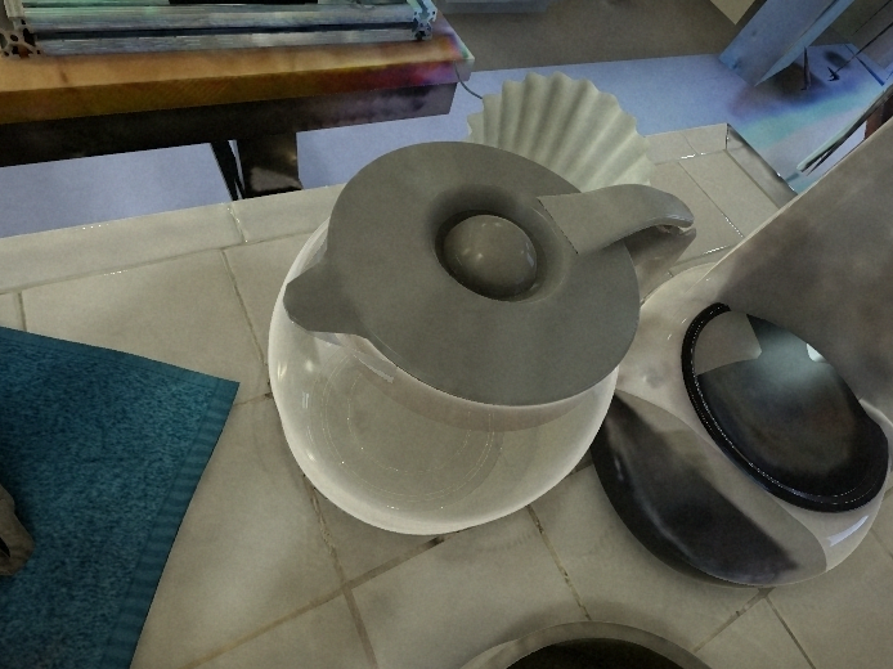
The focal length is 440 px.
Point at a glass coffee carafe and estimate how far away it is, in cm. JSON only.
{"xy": [449, 287], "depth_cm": 12.6}
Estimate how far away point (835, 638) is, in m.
0.26
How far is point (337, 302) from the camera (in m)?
0.12
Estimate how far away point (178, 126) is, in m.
0.54
